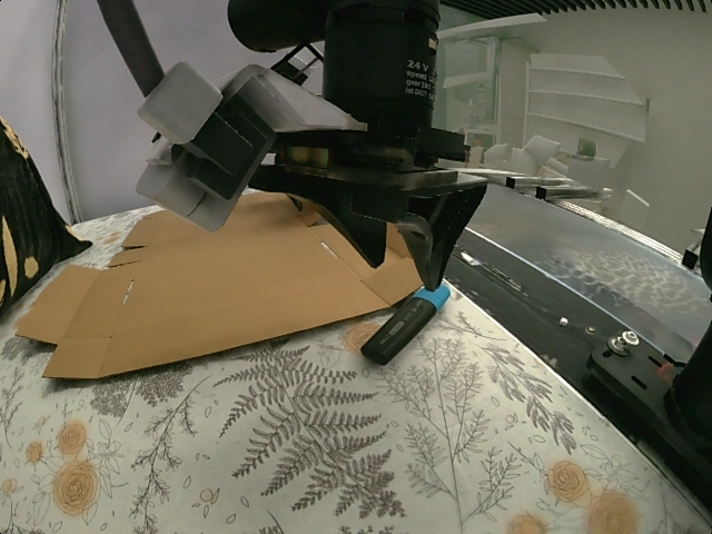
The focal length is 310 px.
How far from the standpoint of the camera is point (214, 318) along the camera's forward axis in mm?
248

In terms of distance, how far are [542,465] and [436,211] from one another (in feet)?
0.501

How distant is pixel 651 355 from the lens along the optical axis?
15.3 centimetres

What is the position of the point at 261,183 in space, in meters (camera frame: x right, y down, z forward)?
(-0.046, -0.041, 0.141)

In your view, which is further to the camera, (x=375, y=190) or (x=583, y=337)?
(x=583, y=337)

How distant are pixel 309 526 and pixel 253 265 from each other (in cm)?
28.7

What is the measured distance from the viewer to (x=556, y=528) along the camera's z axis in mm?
88

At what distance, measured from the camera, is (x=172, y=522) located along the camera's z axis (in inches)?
3.75

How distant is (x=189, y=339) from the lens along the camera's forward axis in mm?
218

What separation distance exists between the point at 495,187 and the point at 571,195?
0.238 meters

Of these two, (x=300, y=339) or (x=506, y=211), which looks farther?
(x=506, y=211)

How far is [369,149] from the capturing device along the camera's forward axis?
10.2 cm

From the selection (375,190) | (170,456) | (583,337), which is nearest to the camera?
(375,190)

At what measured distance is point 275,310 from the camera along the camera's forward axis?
0.260 m

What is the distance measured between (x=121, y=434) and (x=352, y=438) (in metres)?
0.150

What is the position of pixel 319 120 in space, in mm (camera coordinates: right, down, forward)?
(-11, -46, 88)

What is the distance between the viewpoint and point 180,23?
534mm

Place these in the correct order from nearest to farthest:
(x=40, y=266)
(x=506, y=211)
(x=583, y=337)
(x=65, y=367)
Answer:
(x=65, y=367) < (x=583, y=337) < (x=40, y=266) < (x=506, y=211)

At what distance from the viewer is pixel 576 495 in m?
0.101

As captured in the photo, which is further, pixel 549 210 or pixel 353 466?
pixel 549 210

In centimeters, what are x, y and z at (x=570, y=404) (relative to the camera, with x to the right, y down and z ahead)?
(14.7, 9.4, 15.9)

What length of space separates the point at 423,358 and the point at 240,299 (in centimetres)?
17.6
